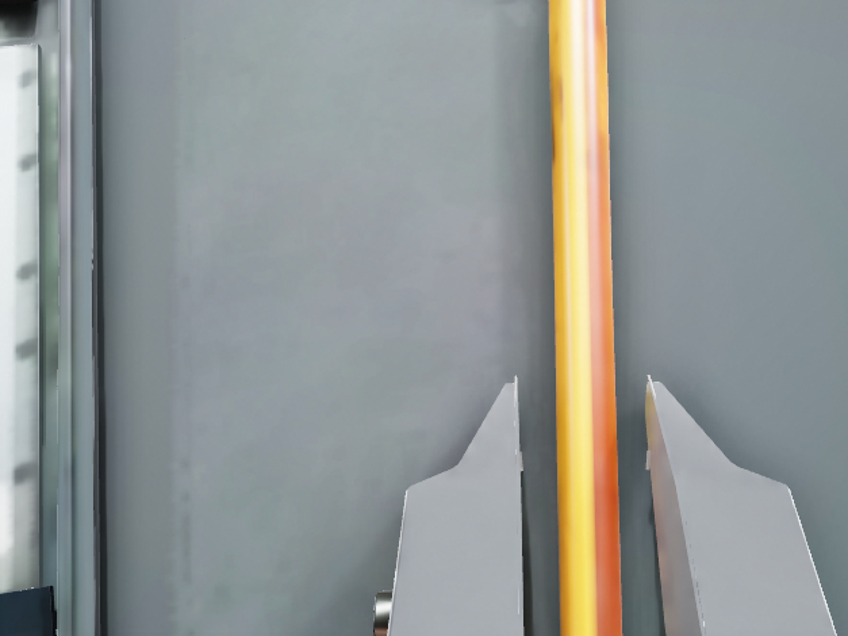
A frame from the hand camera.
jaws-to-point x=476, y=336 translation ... 1.5 cm to the left, then 0.5 cm up, then 0.7 cm forward
